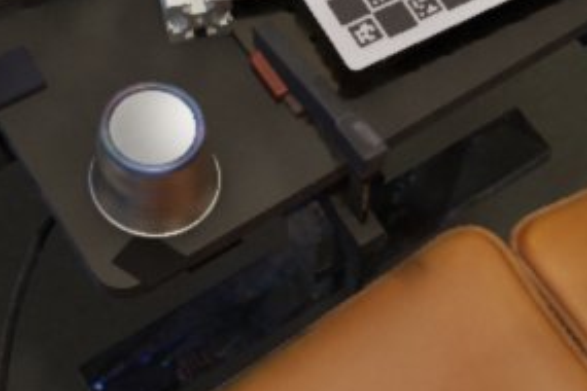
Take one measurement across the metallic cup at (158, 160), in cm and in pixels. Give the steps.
True span ≈ 6.6 cm
Edges: (93, 160), (216, 160)
Span in pixels = 216 - 93 = 123 px
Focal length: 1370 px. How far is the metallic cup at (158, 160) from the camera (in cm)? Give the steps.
Depth = focal length * true span / span in pixels = 1370 * 6.6 / 123 = 73.5 cm
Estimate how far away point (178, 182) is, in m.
0.729
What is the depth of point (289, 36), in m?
0.838
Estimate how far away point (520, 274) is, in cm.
81.6
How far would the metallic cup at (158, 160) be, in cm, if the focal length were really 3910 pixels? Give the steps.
Depth = focal length * true span / span in pixels = 3910 * 6.6 / 123 = 209.8 cm
